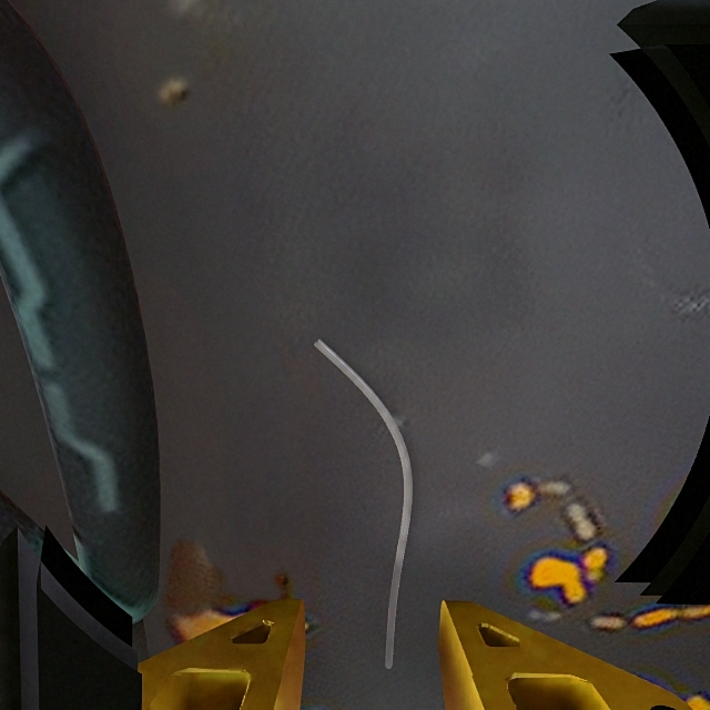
Q: Find the distance between the spot at pixel (244, 382) and the camera.
A. 10.9 cm B. 5.0 cm
A: A
Q: Depth reading at the spot at pixel (637, 182)?
A. 9.4 cm B. 2.2 cm C. 4.6 cm D. 19.2 cm
A: A
Q: How long would a straight line from the spot at pixel (589, 186) to the spot at pixel (637, 182) be?
A: 0.7 cm
Q: Give me the direct distance from the spot at pixel (244, 382) to the spot at pixel (81, 454).
A. 1.5 cm B. 2.9 cm
A: B
